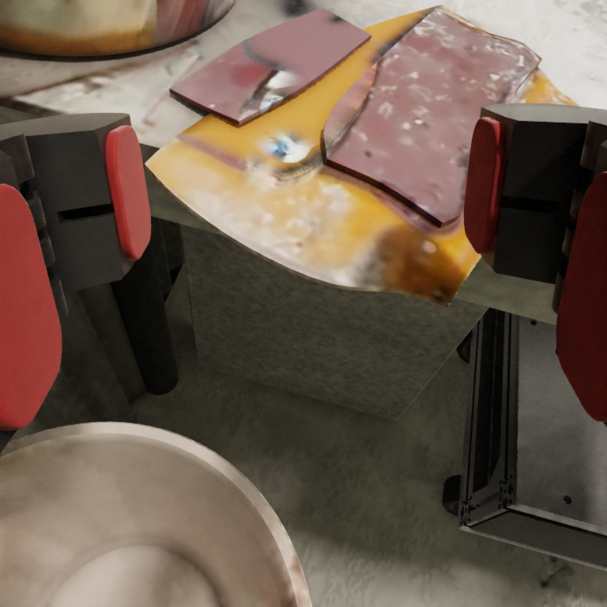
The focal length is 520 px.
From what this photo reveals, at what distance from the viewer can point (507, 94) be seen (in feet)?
0.84

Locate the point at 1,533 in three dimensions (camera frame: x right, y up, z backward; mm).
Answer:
(-217, -165, -371)

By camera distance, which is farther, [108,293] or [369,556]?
[369,556]

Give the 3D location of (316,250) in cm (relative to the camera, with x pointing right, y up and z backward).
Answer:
(0.5, 2.0, -19.6)

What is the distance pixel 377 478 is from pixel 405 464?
0.217ft

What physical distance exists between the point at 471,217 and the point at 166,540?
456 millimetres

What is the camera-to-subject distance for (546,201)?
12.6 centimetres

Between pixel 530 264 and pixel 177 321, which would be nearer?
pixel 530 264

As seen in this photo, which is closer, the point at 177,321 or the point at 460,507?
the point at 460,507

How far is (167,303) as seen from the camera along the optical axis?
1147mm

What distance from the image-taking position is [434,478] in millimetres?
1012

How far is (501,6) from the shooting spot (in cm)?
31.7

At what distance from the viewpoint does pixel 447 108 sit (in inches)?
9.66

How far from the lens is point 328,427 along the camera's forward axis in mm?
1041

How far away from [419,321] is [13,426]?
0.70 meters

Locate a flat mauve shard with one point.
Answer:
[302,62]

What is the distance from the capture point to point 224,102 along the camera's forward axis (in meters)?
0.23

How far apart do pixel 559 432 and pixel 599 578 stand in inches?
20.15
